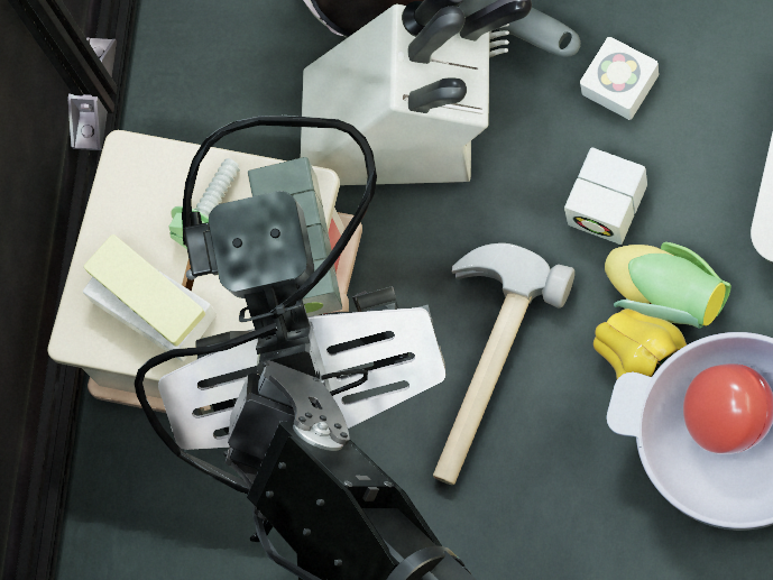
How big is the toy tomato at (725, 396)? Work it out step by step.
Actual span ≈ 5.4 cm
Opposite edges: (725, 364), (725, 454)
Span in the image = 454 - 364 = 90 px
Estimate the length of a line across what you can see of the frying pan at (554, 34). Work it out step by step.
Actual span ≈ 2.1 cm
Opposite edges: (535, 45), (548, 15)
Span in the image = √((548 - 535)² + (45 - 15)²) = 33 px
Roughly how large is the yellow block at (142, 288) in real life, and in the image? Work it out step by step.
Actual span ≈ 7.7 cm
Opposite edges: (97, 250), (191, 329)
Span in the image = √((191 - 97)² + (329 - 250)²) = 123 px
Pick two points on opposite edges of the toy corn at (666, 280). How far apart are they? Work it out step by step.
Actual span ≈ 6.6 cm
Opposite edges: (628, 270), (726, 298)
Span in the image = √((726 - 628)² + (298 - 270)²) = 102 px
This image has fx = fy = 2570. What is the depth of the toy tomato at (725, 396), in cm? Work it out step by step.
Distance from the camera = focal length · actual span / span in the image = 2570 · 5.4 / 90 = 154.2 cm
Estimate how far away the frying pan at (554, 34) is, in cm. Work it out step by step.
Distance from the camera = focal length · actual span / span in the image = 2570 · 2.1 / 33 = 163.5 cm
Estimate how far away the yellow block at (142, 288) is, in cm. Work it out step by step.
Distance from the camera = focal length · actual span / span in the image = 2570 · 7.7 / 123 = 160.9 cm
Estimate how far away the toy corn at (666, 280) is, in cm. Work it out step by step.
Distance from the camera = focal length · actual span / span in the image = 2570 · 6.6 / 102 = 166.3 cm
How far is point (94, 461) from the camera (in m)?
1.651
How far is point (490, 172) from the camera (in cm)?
167.0
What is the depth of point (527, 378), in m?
1.626
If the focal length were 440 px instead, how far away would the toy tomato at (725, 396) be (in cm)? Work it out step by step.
Distance from the camera = focal length · actual span / span in the image = 440 · 5.4 / 90 = 26.4 cm
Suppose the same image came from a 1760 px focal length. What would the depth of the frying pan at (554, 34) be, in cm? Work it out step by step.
Distance from the camera = focal length · actual span / span in the image = 1760 · 2.1 / 33 = 112.0 cm
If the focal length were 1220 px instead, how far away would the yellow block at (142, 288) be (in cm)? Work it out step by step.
Distance from the camera = focal length · actual span / span in the image = 1220 · 7.7 / 123 = 76.4 cm
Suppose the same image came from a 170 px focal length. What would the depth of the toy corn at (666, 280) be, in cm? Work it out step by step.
Distance from the camera = focal length · actual span / span in the image = 170 · 6.6 / 102 = 11.0 cm
